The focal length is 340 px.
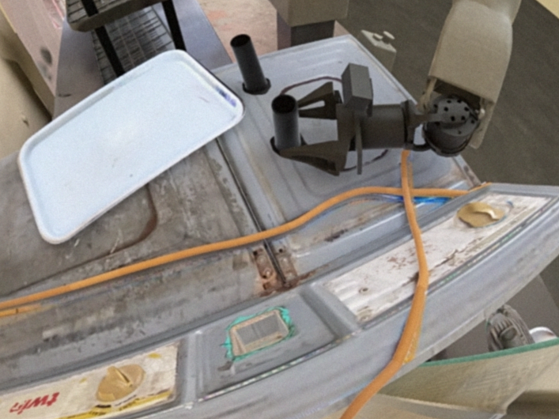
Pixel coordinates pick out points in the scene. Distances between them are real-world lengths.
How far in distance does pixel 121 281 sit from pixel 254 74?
0.347 metres

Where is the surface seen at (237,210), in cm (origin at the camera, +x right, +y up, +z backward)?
(-5.3, -0.2, -43.4)

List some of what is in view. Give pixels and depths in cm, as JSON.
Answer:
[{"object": "orange cord", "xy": [410, 328], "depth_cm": 21.9}, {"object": "white tray", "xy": [107, 171], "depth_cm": 45.0}, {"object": "black tube", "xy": [287, 124], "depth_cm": 39.3}, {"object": "tan knob", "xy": [122, 376], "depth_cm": 25.4}]

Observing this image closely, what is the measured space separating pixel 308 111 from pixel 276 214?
147 mm

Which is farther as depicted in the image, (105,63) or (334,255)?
(105,63)

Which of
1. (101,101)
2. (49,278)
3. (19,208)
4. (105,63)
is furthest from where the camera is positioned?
(105,63)

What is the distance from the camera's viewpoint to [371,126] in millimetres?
388

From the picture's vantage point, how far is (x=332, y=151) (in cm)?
38.3

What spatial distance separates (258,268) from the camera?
1.323 ft

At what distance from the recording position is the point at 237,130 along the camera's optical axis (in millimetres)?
492

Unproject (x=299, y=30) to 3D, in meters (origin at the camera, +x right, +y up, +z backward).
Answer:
(0.052, 0.438, -0.764)

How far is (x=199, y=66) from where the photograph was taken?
52.6 centimetres

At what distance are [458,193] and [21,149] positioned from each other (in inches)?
27.05

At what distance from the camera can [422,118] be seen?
1.183 ft

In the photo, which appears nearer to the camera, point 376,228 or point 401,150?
point 376,228

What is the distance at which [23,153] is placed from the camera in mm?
458

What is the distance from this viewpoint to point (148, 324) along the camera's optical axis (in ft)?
1.218

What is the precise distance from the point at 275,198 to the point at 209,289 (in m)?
0.143
